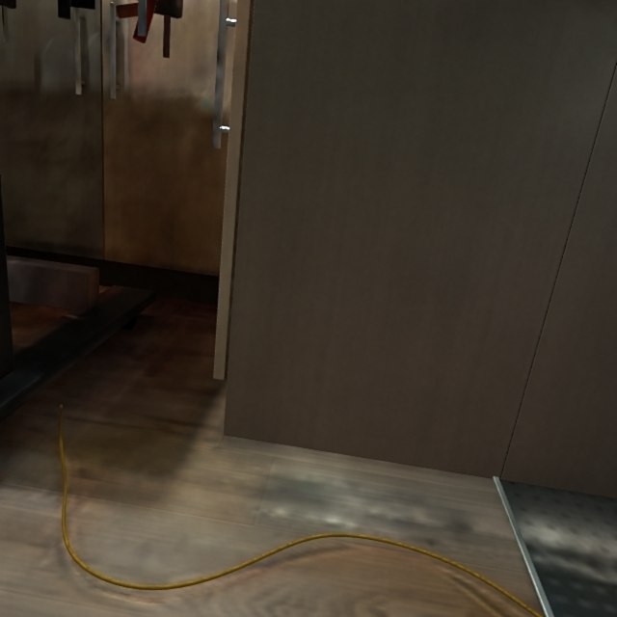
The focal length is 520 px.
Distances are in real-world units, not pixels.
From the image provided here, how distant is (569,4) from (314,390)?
1.985 ft

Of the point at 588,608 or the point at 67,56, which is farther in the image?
the point at 67,56

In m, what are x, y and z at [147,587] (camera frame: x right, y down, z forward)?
(-0.169, 0.292, 0.540)

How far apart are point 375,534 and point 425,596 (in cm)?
10.2

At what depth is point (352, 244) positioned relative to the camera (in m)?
0.728

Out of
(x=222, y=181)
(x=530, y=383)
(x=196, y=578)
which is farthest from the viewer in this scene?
(x=222, y=181)

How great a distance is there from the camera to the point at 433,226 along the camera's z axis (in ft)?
2.324

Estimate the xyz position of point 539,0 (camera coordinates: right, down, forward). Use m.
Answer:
(0.275, -0.366, 0.614)

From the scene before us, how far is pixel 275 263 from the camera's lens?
748 mm

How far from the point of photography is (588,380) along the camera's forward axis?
753 mm

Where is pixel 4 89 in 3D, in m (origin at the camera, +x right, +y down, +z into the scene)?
(-0.749, -0.540, 1.271)

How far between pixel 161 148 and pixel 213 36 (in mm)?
287

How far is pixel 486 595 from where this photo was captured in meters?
0.603

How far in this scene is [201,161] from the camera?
1.275 m

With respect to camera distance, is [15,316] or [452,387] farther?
[15,316]

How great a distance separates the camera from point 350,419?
814mm

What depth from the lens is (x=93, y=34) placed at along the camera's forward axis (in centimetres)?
121.0

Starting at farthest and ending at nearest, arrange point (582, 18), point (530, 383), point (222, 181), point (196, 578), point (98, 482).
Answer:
point (222, 181) → point (530, 383) → point (98, 482) → point (582, 18) → point (196, 578)

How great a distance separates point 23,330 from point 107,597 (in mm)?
775

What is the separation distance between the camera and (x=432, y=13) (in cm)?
63.0

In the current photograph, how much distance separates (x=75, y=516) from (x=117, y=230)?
873 millimetres

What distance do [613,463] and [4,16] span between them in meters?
1.447

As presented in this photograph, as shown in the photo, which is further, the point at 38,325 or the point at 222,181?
the point at 222,181
